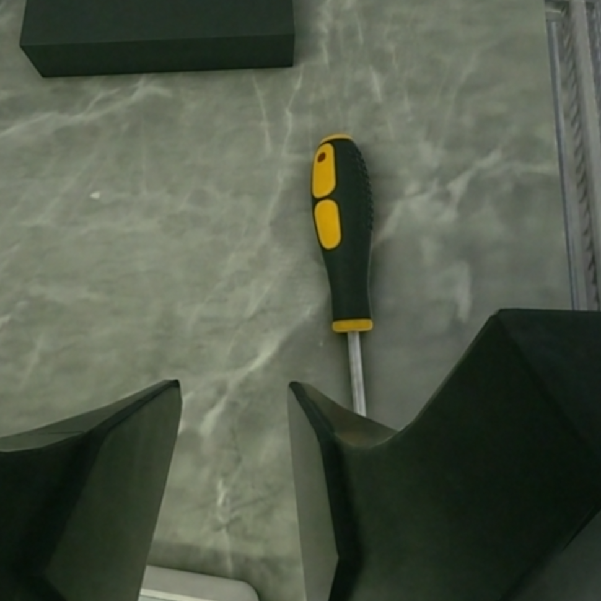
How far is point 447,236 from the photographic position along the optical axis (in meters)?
0.229

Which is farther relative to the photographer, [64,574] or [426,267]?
[426,267]

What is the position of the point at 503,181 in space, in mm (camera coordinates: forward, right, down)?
(239, 115, -69)

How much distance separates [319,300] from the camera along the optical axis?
216mm

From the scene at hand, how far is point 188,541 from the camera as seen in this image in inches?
7.40

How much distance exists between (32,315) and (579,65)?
378mm

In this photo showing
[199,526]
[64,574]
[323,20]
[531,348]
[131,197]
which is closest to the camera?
[531,348]

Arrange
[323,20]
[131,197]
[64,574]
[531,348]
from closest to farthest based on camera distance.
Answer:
1. [531,348]
2. [64,574]
3. [131,197]
4. [323,20]

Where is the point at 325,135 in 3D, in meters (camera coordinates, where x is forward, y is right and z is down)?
(0.238, 0.014, -0.098)

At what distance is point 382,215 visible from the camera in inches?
9.02

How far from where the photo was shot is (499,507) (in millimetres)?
25

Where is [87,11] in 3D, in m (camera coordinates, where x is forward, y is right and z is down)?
(0.216, -0.124, -0.168)

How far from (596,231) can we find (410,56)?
0.508ft

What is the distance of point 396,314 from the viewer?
21.8 centimetres

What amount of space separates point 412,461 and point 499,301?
8.21 inches

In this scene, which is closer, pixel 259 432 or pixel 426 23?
pixel 259 432

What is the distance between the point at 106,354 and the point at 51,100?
0.162 meters

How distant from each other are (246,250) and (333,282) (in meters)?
0.051

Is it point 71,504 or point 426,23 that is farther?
point 426,23

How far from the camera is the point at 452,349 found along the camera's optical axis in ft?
0.708

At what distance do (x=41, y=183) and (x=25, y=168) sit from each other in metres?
0.015

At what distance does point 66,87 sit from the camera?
0.233 metres

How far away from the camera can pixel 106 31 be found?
0.702 ft
